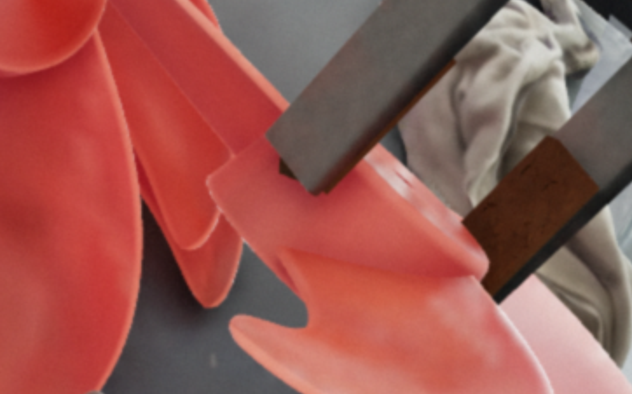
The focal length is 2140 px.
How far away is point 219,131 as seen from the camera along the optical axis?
599mm

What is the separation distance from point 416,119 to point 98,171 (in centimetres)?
22.1

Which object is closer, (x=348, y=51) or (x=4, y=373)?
(x=348, y=51)

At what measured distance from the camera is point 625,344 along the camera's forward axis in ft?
3.157

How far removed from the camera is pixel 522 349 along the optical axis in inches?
19.83

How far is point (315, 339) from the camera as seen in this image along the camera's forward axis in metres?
0.421

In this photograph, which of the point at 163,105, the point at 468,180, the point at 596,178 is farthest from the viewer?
the point at 468,180

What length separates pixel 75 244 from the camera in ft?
2.545

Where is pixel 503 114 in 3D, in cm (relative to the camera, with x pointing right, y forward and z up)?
(8.3, 94.7, 3.7)

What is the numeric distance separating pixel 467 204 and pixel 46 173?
0.727ft

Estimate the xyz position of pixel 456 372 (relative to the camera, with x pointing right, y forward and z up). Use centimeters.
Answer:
(3.0, 45.5, -3.7)

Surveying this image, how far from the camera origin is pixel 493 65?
0.963 metres

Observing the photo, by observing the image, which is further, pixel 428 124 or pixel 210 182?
pixel 428 124

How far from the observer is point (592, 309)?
93.6 centimetres

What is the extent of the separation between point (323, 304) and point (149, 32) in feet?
0.486

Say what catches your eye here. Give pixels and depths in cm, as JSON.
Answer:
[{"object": "red fan blade", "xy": [446, 353], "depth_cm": 46.9}]

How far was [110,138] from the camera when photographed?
0.771 meters

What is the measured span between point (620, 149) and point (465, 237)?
5.0 cm
